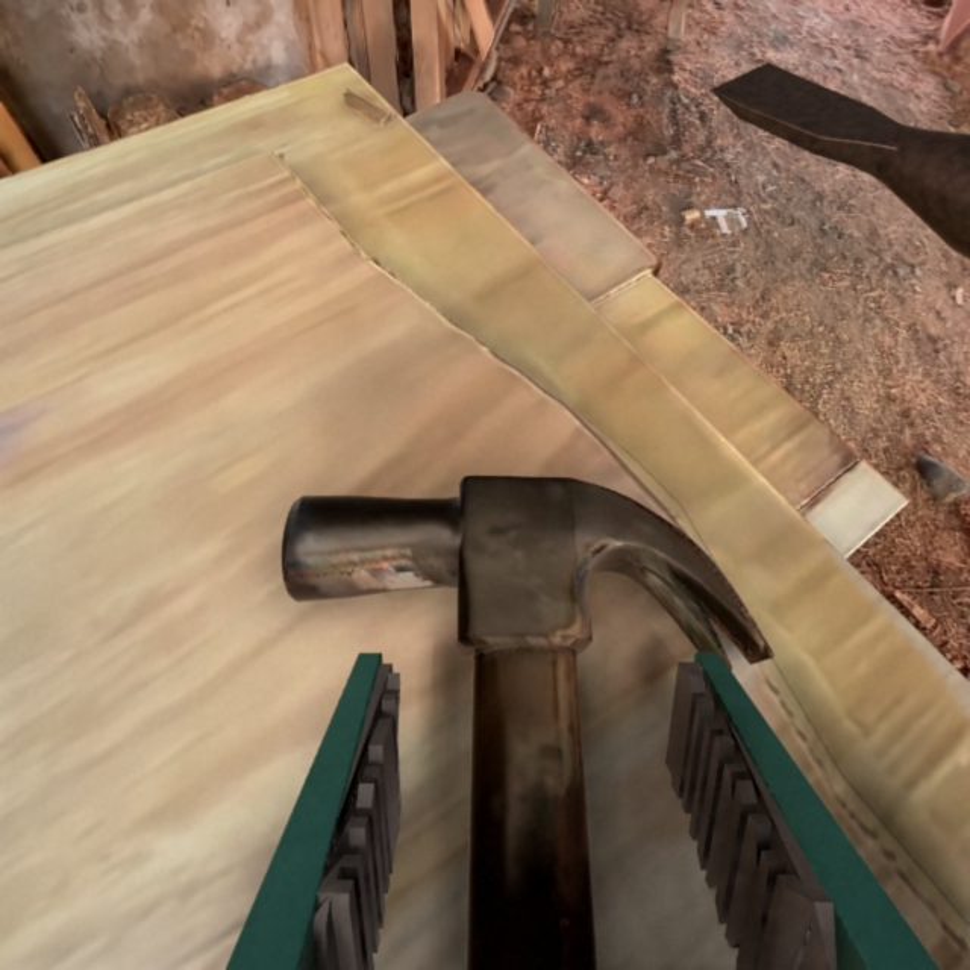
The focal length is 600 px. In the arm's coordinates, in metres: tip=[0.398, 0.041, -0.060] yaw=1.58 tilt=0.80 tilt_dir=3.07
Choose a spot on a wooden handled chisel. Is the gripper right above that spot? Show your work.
Wooden handled chisel: pixel (925, 185)
Where the gripper would land: (514, 723)
Gap right in the image ≈ 0.102 m
Gap up in the image ≈ 0.125 m
Image right, in the arm's axes = (cos(yaw), sin(yaw)) = (cos(1.58), sin(1.58)) = (-0.009, 1.000)
Image up, in the arm's axes = (-sin(yaw), cos(yaw)) = (-1.000, -0.009)
Move = gap right * image right + gap up * image up = 0.102 * (-0.009, 1.000) + 0.125 * (-1.000, -0.009) = (-0.126, 0.101) m
New position = tip + move = (0.398, 0.041) + (-0.126, 0.101) = (0.272, 0.142) m
Length of the move = sqrt((-0.126)^2 + 0.101^2) = 0.161 m
Lined up (within 0.02 m)? 0.161 >= 0.02, so no
